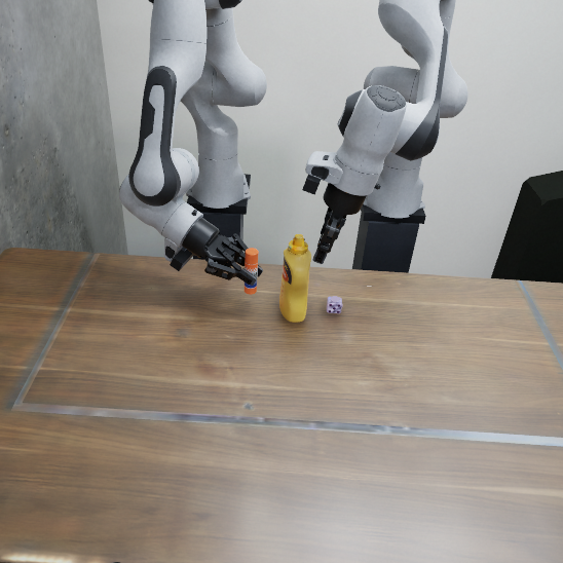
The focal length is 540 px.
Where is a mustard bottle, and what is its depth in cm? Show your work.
Pixel: (289, 292)
Edges: (281, 284), (308, 286)
Span in pixels = √((308 - 281)² + (286 - 284)²) = 27 px
Real span ≈ 5.9 cm
Depth = focal length · real span / span in pixels = 540 · 5.9 / 27 = 118.0 cm
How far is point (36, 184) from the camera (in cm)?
152.6
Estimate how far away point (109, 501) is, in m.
0.822
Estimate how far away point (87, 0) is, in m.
1.821
